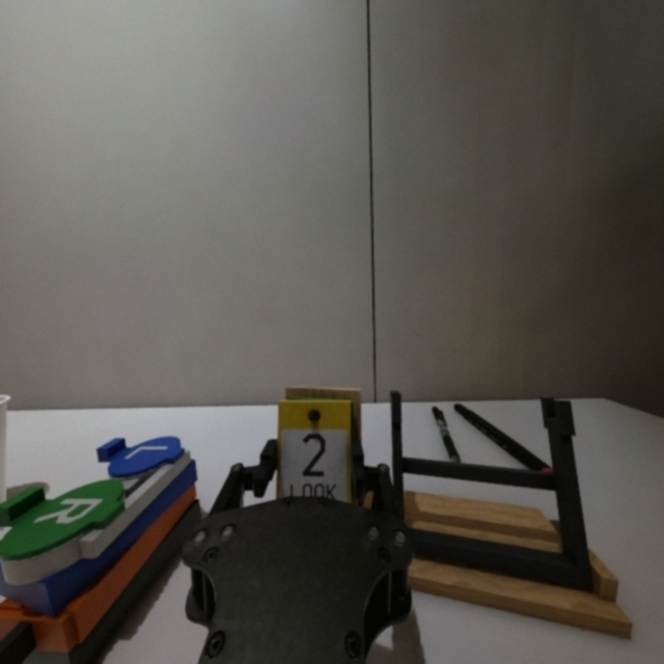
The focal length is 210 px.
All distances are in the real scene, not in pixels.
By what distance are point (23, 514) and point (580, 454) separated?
0.498 m

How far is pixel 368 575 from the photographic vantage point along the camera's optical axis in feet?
0.231

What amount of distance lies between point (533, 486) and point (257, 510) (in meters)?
0.183

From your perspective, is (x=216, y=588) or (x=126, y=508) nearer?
(x=216, y=588)

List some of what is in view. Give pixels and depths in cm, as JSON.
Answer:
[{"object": "orange rectangular block", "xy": [43, 634], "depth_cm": 10.2}, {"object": "black rectangular block", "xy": [170, 545], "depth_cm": 15.9}, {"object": "lidded container", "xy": [24, 551], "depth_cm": 9.8}, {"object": "black marker pen", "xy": [505, 442], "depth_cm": 25.6}, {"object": "stand", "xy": [467, 566], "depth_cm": 13.8}]

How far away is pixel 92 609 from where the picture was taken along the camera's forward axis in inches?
4.37

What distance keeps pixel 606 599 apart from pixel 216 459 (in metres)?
0.342

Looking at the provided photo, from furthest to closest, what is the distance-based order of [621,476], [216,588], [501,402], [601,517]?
1. [501,402]
2. [621,476]
3. [601,517]
4. [216,588]

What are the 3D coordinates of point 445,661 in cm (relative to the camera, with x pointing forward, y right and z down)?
(10.8, 6.0, 17.4)

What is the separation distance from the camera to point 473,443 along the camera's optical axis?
0.277 m

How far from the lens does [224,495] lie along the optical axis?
10.5 centimetres

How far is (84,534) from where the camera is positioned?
0.110m

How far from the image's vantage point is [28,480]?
9.49 inches

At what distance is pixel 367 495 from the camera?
7.61 inches

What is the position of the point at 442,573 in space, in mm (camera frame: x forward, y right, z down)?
(135, 73, 159)

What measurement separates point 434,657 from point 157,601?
0.172 metres

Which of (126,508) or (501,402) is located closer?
(126,508)

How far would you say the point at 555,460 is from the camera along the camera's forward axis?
0.140 meters
